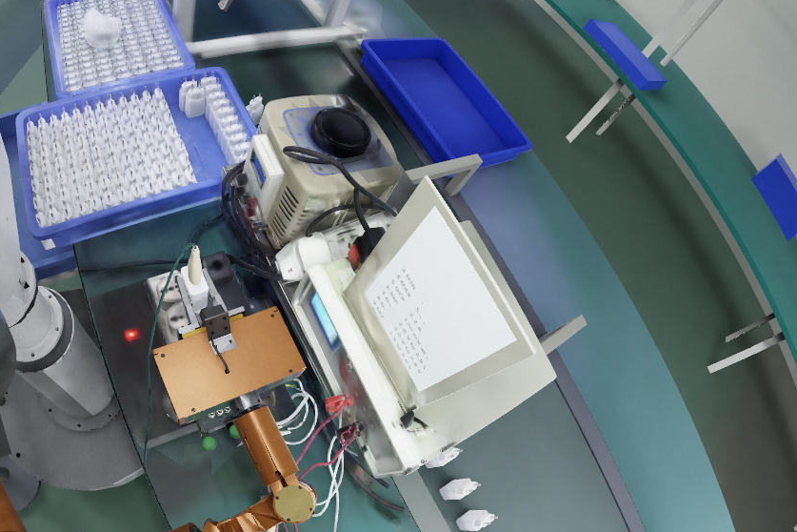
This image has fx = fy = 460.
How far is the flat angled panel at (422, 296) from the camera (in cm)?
46.0
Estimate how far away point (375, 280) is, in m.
0.52
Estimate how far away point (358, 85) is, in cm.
121.5
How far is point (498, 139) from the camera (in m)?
1.26
